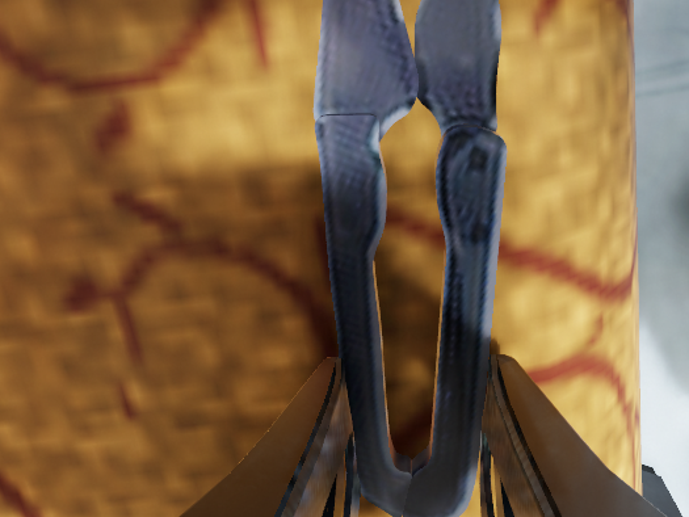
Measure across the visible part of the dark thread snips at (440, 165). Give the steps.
Actual size ≈ 2.8 cm
Edge pixels: (320, 171), (506, 162)
Apparent size = √((506 − 320)² + (171 − 162)²) = 186 px
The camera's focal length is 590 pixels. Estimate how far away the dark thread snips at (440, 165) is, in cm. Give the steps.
Distance from the camera = focal length × actual size ÷ apparent size = 590 × 2.8 ÷ 186 = 8.9 cm
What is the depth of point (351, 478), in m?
0.091
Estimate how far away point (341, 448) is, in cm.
8.4
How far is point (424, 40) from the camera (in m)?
0.086
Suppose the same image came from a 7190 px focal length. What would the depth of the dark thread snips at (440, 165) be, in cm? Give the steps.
Distance from the camera = focal length × actual size ÷ apparent size = 7190 × 2.8 ÷ 186 = 108.2 cm
